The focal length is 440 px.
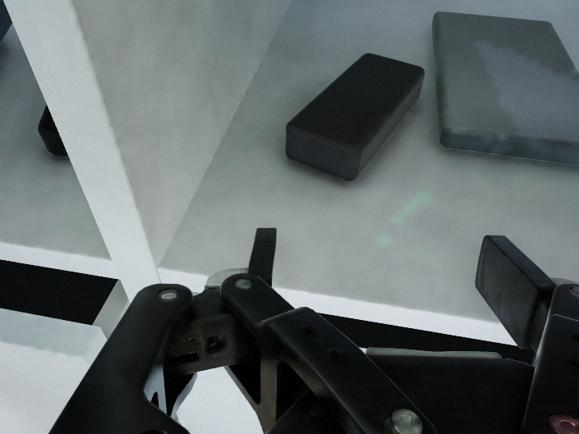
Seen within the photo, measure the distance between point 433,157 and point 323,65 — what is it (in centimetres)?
12.8

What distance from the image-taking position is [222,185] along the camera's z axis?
236 mm

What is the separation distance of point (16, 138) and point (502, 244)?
0.878ft

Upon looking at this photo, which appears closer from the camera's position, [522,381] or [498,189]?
[522,381]

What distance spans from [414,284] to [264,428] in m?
0.109

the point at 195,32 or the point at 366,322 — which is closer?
the point at 195,32

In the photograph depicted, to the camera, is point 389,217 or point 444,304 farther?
point 389,217

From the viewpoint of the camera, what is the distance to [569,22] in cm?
40.6

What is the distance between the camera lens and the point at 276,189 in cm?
23.5

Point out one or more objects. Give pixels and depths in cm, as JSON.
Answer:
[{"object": "large grey slab", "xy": [491, 99], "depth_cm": 27.7}, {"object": "black power bank", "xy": [341, 108], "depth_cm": 24.7}]

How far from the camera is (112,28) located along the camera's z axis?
0.443ft

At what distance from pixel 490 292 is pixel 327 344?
89mm

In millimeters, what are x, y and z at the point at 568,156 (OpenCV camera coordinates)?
(158, -34, 248)

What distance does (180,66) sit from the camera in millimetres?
189

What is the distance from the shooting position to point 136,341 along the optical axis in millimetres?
92

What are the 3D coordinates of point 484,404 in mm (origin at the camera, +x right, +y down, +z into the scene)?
(36, 35, 82)

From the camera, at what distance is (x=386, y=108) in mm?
248

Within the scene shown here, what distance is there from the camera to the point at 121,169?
15.5 cm
